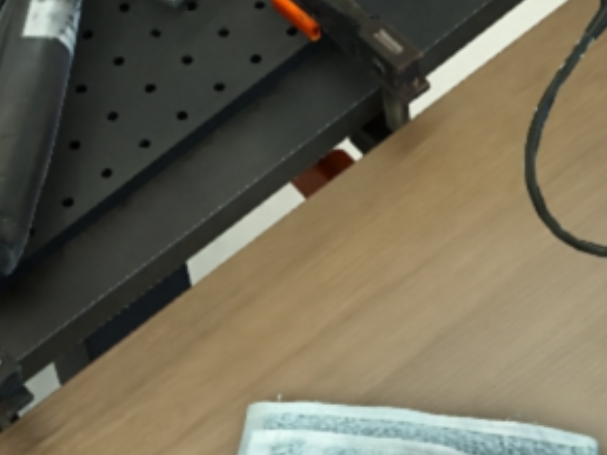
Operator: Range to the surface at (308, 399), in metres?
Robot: 1.40 metres or so.
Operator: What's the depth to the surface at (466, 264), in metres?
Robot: 1.44 metres, roughly.
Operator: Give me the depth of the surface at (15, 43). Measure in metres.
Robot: The depth is 1.45 metres.
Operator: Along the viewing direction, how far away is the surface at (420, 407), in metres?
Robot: 1.39 metres, roughly.
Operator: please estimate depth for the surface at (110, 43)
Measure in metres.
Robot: I'd say 1.52 metres.
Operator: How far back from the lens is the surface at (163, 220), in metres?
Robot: I'd say 1.46 metres.
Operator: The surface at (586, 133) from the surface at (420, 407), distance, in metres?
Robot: They're about 0.18 metres apart.
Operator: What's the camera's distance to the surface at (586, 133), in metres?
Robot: It's 1.48 metres away.
